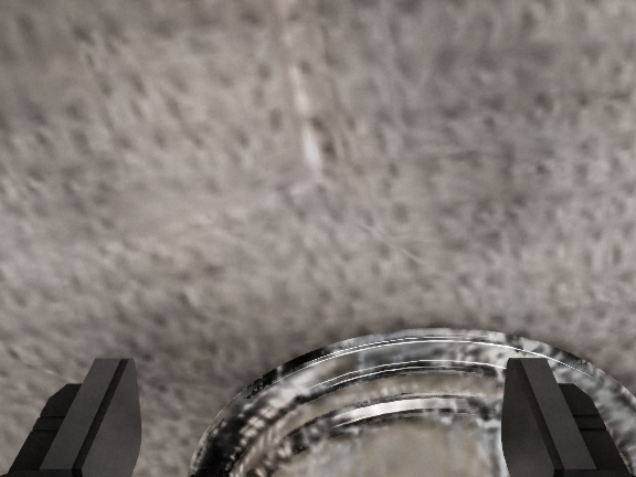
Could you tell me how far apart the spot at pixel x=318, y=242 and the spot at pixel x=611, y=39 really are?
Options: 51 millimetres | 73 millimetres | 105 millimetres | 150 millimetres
73 millimetres
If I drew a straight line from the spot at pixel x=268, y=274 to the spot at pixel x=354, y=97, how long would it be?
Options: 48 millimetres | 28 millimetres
48 millimetres
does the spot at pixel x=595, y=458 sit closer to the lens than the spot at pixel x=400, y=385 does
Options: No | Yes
Yes
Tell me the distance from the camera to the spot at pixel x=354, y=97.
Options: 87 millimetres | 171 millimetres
171 millimetres
